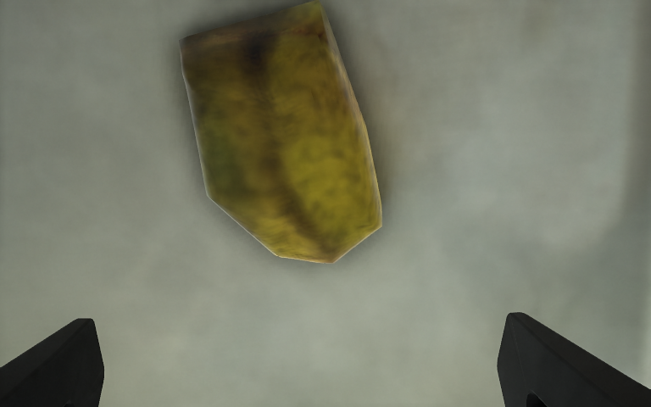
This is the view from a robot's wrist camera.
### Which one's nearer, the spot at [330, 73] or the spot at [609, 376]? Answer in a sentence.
That's the spot at [609, 376].

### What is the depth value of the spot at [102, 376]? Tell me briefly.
Depth: 114 mm.

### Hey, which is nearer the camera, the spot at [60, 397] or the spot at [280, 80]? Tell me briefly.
The spot at [60, 397], I think.

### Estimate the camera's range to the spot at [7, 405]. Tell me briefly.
78 mm or so.

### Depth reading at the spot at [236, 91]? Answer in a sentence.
I'd say 134 mm.

